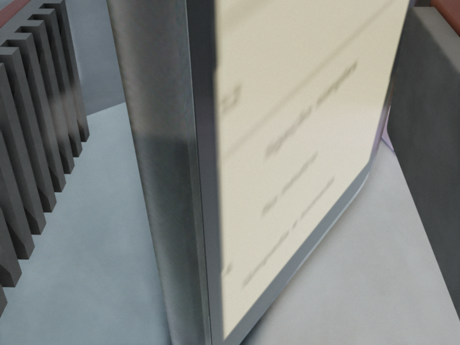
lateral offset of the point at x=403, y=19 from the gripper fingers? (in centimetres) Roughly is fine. 4 centimetres right
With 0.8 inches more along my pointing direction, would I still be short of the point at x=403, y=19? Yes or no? Yes
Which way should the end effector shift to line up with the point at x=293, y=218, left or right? Right
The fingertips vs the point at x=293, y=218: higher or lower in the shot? Higher
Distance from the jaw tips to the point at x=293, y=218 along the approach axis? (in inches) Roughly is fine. 1 inch
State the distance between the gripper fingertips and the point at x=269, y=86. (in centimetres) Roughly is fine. 1 centimetre
